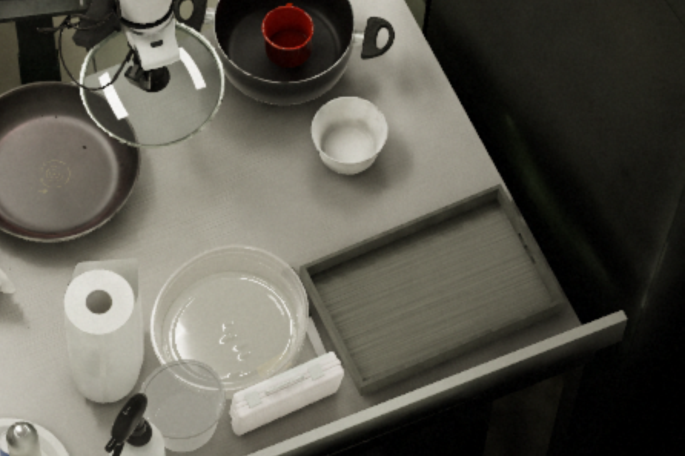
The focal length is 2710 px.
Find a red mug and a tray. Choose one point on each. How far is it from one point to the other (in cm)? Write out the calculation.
Red mug: at (294, 43), depth ~ 478.0 cm
Tray: at (490, 289), depth ~ 456.5 cm
Gap across the image ~ 54.1 cm
Depth gap = 478.0 - 456.5 = 21.5 cm
Total distance = sqrt(gap across the image**2 + depth gap**2) = sqrt(54.1**2 + 21.5**2) = 58.2 cm
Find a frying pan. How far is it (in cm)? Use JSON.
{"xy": [51, 180], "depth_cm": 467.7}
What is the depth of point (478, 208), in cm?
463.1
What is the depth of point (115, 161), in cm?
468.8
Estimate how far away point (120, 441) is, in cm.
415.8
